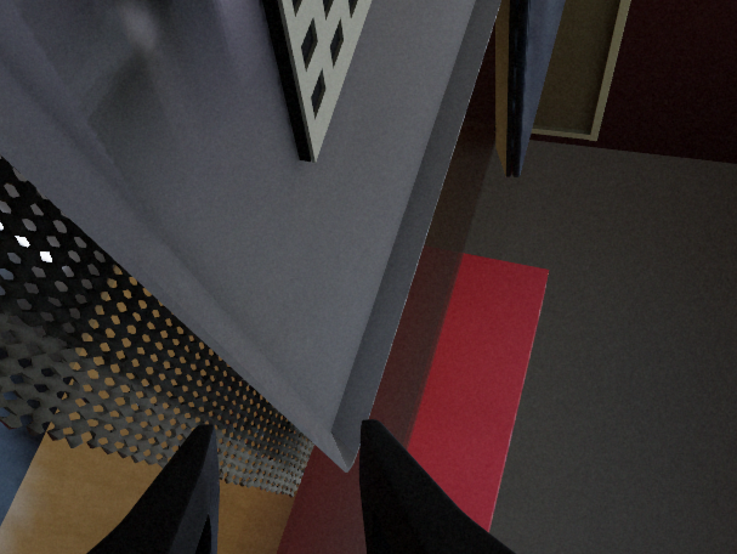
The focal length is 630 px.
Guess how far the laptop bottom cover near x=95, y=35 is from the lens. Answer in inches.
3.1
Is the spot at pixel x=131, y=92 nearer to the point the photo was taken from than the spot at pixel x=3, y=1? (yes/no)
no
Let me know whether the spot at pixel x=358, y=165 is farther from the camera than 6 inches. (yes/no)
yes
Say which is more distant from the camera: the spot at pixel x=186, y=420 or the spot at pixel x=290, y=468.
spot at pixel x=290, y=468
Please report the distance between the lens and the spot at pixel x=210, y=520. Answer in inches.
3.9
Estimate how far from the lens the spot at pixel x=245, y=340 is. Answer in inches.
5.7
